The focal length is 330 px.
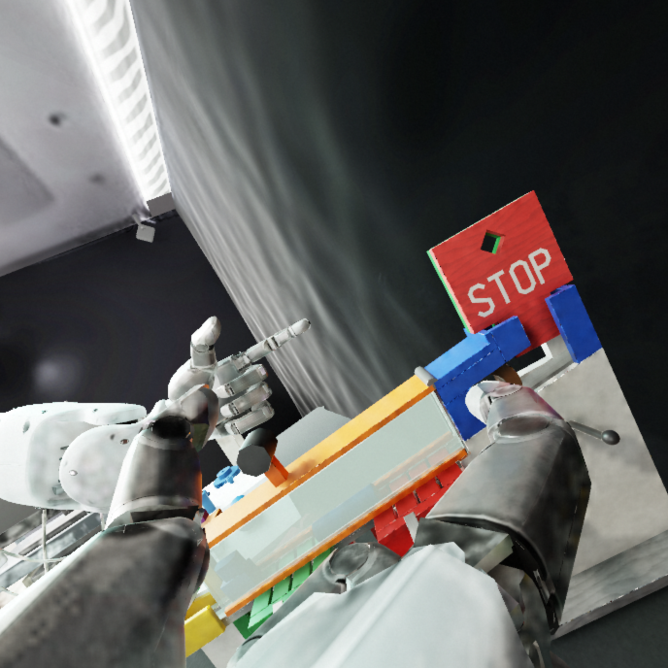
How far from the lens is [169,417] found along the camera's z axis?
107 millimetres

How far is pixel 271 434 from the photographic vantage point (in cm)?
21.1

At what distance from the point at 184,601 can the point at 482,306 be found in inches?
7.24

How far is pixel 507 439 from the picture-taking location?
0.073 metres

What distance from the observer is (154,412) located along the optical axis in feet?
1.153

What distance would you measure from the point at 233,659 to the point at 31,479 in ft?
1.323

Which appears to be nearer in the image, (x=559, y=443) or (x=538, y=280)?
(x=559, y=443)

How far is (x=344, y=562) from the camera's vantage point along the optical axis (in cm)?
8.6

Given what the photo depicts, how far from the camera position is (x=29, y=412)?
36.1 centimetres

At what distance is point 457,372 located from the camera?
185 millimetres

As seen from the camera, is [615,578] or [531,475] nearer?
[531,475]

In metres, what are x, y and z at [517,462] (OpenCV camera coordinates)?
(0.036, 0.025, 0.061)

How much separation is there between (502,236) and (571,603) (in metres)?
0.224

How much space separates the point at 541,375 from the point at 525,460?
0.176m

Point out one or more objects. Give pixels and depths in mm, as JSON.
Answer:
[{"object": "tag", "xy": [515, 275], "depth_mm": 186}]

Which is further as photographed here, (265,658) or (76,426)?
(76,426)

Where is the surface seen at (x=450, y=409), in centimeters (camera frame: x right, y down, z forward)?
(6.8, 4.5, 18.7)

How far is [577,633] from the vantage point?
0.595ft
